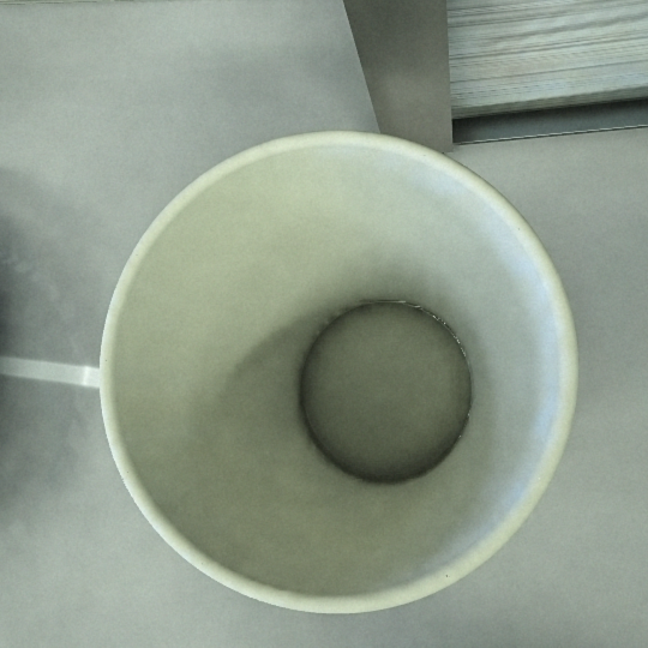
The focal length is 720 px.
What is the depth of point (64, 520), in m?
0.258
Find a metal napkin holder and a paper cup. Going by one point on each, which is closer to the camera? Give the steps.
Metal napkin holder: at (401, 17), depth ≈ 17.1 cm
Paper cup: at (384, 438), depth ≈ 22.8 cm
Comparison: 17.1 < 22.8
Answer: metal napkin holder
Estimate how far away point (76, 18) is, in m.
0.308
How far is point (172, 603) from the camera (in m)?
0.242
